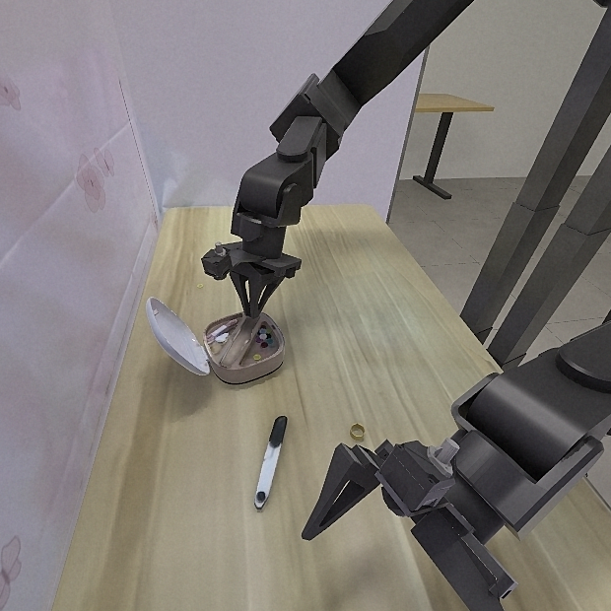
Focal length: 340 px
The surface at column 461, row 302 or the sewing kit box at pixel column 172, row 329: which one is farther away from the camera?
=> surface at column 461, row 302
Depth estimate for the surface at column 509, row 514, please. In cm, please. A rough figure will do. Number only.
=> 20
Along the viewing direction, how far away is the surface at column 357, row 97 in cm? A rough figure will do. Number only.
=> 64
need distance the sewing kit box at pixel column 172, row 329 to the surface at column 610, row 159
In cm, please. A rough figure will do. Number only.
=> 69
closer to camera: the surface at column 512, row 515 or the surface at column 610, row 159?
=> surface at column 512, row 515
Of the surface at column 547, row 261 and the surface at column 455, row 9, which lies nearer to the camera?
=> surface at column 455, row 9
